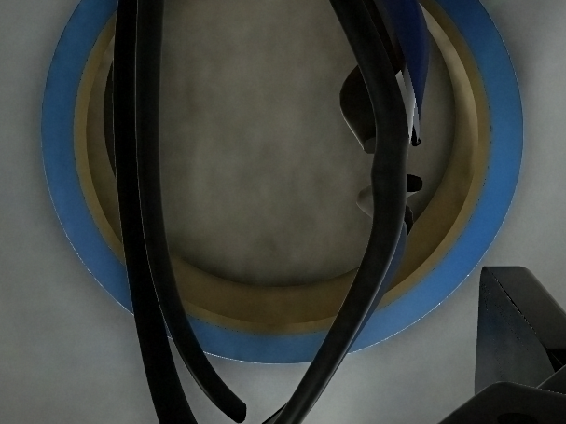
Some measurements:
Find which of the glasses seen at (x=387, y=65) and point (x=16, y=260) lies farther from the camera.
[a] the glasses seen at (x=387, y=65) [b] point (x=16, y=260)
[b] point (x=16, y=260)
Please report the distance between the lens and point (x=445, y=116).
[a] 12.0 cm [b] 25.1 cm [c] 5.7 cm
[b] 25.1 cm
What's the range from the camera to point (x=456, y=123)?
[a] 17.5 cm [b] 51.1 cm [c] 25.0 cm [d] 35.7 cm
[c] 25.0 cm
